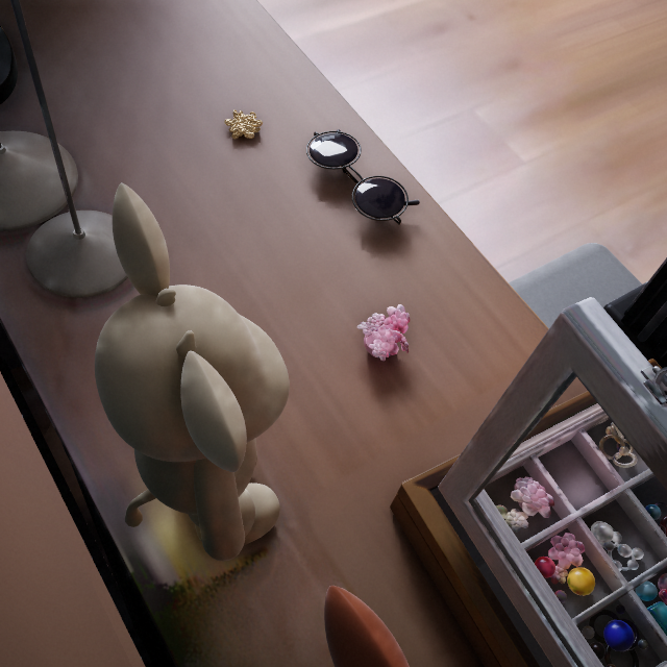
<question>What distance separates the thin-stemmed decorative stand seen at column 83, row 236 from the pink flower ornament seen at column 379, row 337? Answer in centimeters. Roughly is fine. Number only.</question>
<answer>26</answer>
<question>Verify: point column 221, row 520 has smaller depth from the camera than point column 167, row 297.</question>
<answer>Nope.</answer>
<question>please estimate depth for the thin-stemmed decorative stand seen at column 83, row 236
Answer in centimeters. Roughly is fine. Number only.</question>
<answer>64</answer>
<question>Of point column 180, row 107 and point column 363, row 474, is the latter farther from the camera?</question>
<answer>Nope.</answer>
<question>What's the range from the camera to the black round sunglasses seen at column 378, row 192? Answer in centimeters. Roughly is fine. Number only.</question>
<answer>72</answer>
